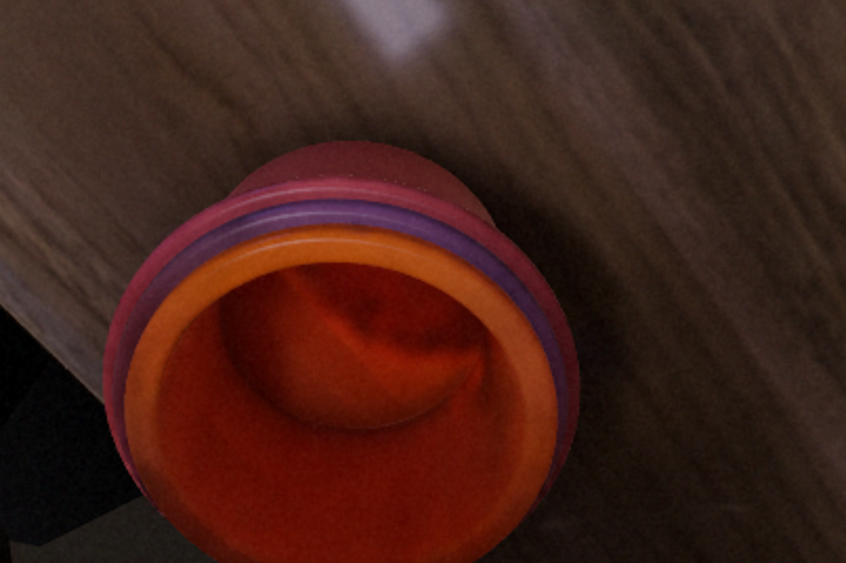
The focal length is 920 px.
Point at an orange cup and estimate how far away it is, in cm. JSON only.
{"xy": [416, 444], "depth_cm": 15.8}
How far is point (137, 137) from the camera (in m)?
0.162
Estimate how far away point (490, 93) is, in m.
0.158
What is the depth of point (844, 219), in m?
0.166
